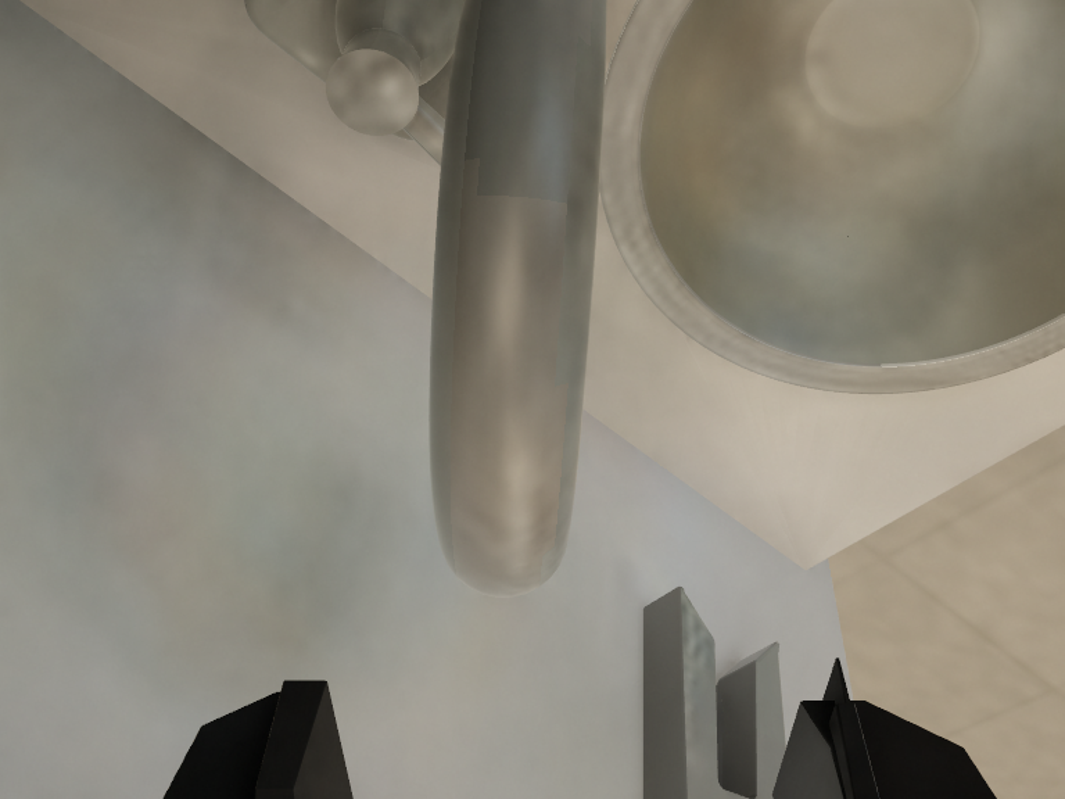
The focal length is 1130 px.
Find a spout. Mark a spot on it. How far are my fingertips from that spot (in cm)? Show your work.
Where the fingertips would meet: at (569, 721), depth ≈ 11.3 cm
Spout: at (505, 291), depth ≈ 12.6 cm
Ahead = object depth - fingertip depth = 12.6 - 11.3 = 1.3 cm
Right of the fingertips ≈ -0.7 cm
Down from the fingertips ≈ -4.4 cm
Distance = sqrt(ahead^2 + right^2 + down^2) = sqrt(1.3^2 + (-0.7)^2 + (-4.4)^2) = 4.6 cm
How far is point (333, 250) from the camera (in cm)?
30.1
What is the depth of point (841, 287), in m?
0.341
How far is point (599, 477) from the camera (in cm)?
33.0
